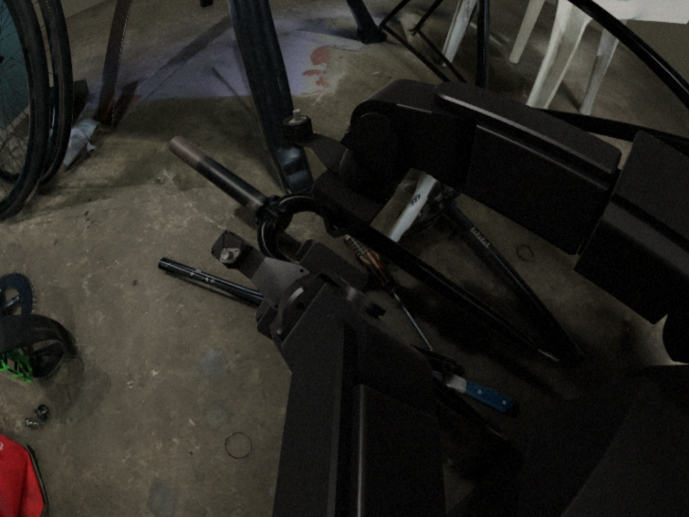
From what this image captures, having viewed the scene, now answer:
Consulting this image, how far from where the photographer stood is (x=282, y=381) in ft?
1.56

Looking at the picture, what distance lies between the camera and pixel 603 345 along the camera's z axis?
20.64 inches

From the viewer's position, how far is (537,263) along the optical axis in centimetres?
60.8

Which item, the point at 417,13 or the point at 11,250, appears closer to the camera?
the point at 11,250

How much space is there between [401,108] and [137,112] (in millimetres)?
833

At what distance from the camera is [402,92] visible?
271 mm

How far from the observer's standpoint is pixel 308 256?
12.83 inches

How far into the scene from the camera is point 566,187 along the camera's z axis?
7.85 inches

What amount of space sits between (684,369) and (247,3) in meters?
0.75

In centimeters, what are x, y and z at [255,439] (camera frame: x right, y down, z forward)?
(-11.9, 24.1, 42.8)

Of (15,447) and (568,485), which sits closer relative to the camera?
(568,485)

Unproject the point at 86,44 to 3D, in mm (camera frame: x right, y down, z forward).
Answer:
(-1116, -928, 1079)

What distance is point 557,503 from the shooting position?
200 millimetres

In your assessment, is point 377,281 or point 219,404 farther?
point 377,281

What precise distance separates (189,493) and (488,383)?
1.491ft

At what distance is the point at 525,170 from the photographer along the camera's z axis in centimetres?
21.7

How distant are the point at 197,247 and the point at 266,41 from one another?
36.4 centimetres
